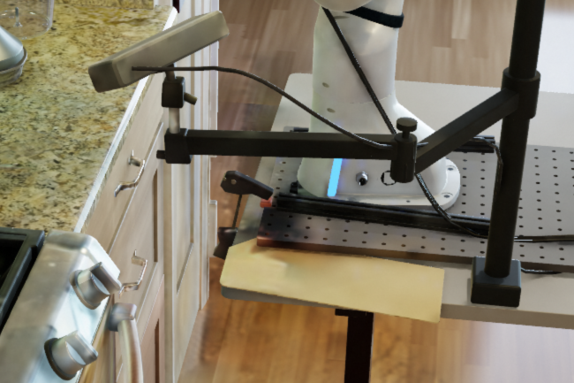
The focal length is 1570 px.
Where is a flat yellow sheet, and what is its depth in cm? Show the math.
Pixel: (298, 269)
Opposite edges: (225, 259), (441, 296)
Size in pixels = √((441 − 225)² + (296 − 259)²) = 219 px
Real size ≈ 28.1 cm
Depth = focal length × real size ÷ size in pixels = 1570 × 28.1 ÷ 219 = 201.4 cm
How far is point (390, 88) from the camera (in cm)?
208.3
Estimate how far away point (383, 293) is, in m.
1.964
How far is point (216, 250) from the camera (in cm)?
215.7
